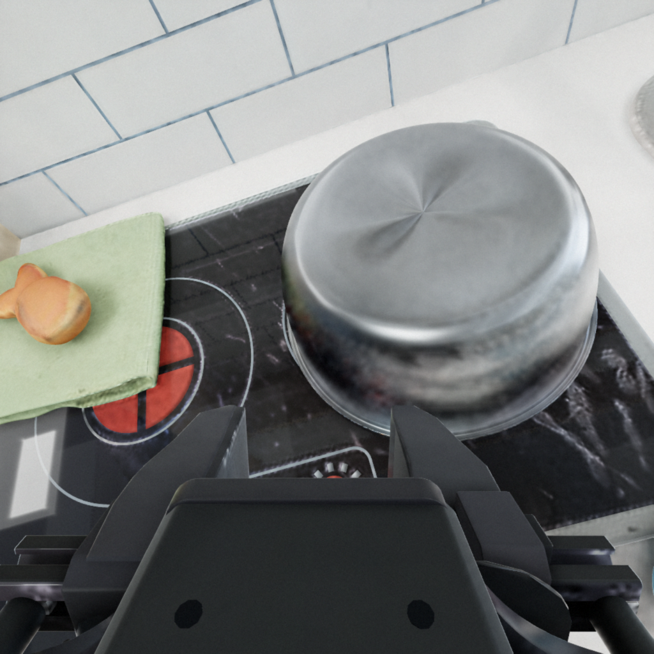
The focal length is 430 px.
Prompt: which of the spot at (468, 258) and the orange fish @ (34, 296) does the camera see from farther away
Response: the orange fish @ (34, 296)

Prompt: Give me the depth of the spot at (168, 421).
Response: 17.7 centimetres

Prompt: Which one is more distant from the lens: the spot at (32, 158) or the spot at (464, 175)?
Response: the spot at (32, 158)

